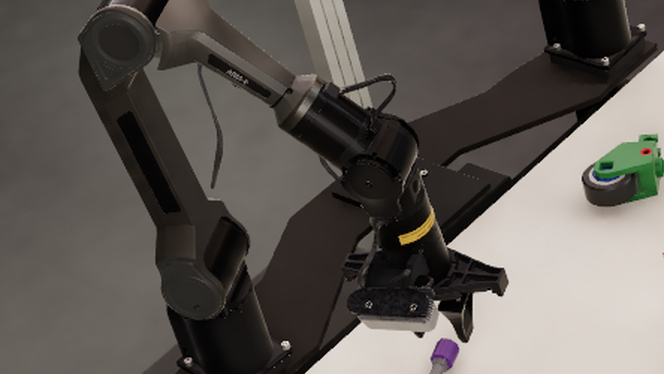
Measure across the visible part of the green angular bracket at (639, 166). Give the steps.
Actual size ≈ 7.2 cm
Opposite edges: (598, 177), (663, 161)
Size in the image = sqrt((663 - 598)^2 + (177 - 161)^2) = 67 px
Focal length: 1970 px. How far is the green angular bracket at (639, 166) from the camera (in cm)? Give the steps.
Depth = focal length * actual size / size in the image = 1970 * 7.2 / 67 = 211.7 cm
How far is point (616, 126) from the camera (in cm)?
219.0
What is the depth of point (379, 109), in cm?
173.8
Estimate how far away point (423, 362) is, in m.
1.937
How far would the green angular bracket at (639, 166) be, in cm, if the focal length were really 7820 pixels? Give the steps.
Depth = focal length * actual size / size in the image = 7820 * 7.2 / 67 = 840.4 cm
